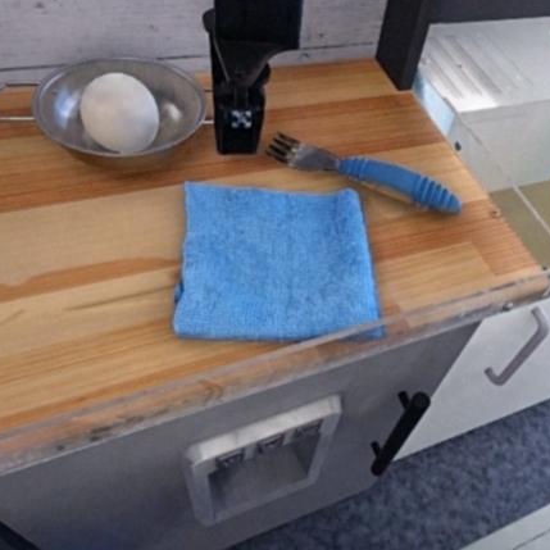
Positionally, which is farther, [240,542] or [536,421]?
[536,421]

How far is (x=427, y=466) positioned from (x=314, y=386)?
0.50 meters

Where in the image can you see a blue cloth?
(254, 272)

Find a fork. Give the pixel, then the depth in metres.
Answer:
(364, 172), 0.351 metres

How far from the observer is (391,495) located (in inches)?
29.60

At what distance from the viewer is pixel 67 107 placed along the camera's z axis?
37.0cm

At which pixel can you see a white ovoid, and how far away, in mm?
(112, 96), 339 mm

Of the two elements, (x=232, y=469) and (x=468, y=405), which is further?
(x=468, y=405)

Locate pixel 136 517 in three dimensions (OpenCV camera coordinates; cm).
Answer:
(-10.8, 19.6, 45.7)

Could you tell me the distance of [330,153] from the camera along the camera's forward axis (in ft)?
1.22

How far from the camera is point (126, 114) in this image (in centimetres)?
34.1

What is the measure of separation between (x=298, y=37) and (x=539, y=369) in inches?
20.84

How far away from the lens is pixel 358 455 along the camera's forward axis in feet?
1.85

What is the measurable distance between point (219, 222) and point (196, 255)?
3.3 cm

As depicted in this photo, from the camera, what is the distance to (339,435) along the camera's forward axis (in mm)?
481

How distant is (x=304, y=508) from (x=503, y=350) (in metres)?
0.32

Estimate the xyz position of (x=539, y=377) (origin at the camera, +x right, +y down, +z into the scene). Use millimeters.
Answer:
(351, 137, 676)

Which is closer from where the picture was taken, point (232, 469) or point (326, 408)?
point (326, 408)

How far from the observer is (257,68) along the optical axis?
0.29m

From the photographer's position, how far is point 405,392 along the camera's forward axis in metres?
0.45
